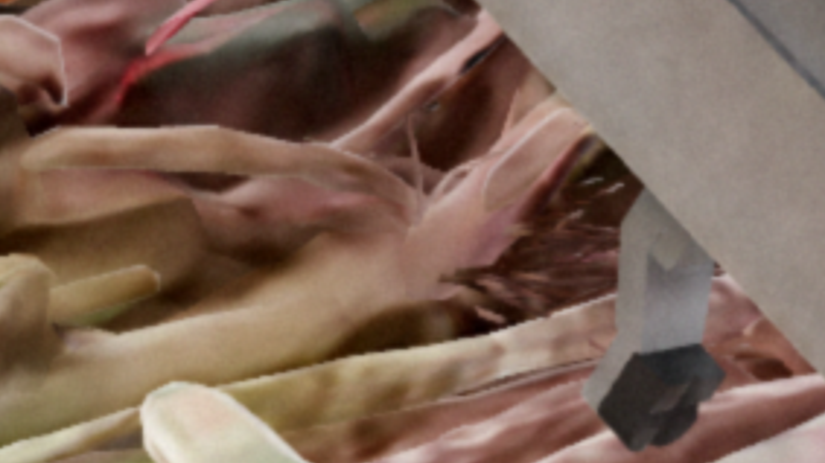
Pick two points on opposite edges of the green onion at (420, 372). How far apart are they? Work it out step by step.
Physical size ~ 1.1 cm
Opposite edges: (415, 349), (428, 404)
Size in the image = sqrt((428 - 415)**2 + (404 - 349)**2) = 57 px
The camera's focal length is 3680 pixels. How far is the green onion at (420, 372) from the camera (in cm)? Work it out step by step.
Depth = focal length * physical size / size in the image = 3680 * 1.1 / 57 = 71.0 cm
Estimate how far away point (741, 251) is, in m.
0.633
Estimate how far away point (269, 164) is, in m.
0.734
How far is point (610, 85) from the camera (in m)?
0.648
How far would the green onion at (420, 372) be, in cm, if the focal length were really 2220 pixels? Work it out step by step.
Depth = focal length * physical size / size in the image = 2220 * 1.1 / 57 = 42.8 cm
